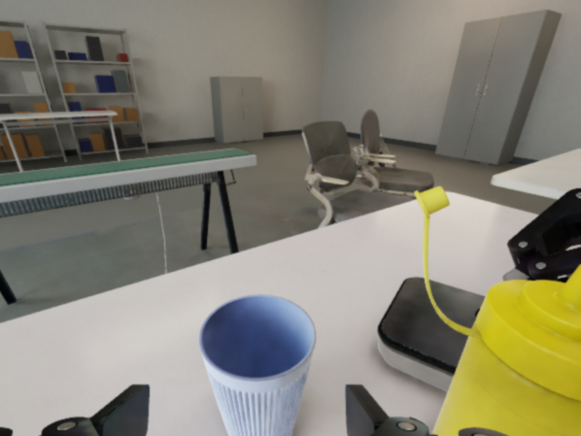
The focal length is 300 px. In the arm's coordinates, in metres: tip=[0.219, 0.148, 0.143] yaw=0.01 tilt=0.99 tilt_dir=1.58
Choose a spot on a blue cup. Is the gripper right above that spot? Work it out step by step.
Blue cup: at (260, 358)
Going straight down, the gripper lands: below the picture
Error right in the picture: about 0.001 m
Error up in the picture: about 0.098 m
Picture right, in the arm's axes = (cos(yaw), sin(yaw)) = (cos(0.01), sin(0.01)) = (1.000, 0.010)
Picture up, in the arm's axes = (-sin(yaw), cos(yaw)) = (-0.010, 1.000)
Move = error right * picture right + error up * picture up = 0.001 * (1.000, 0.010) + 0.098 * (-0.010, 1.000) = (0.000, 0.098) m
Target = tip + move = (0.219, 0.148) + (0.000, 0.098) = (0.219, 0.246) m
Distance to move = sqrt(0.000^2 + 0.098^2) = 0.098 m
Lined up (within 0.02 m)? 0.098 >= 0.02, so no
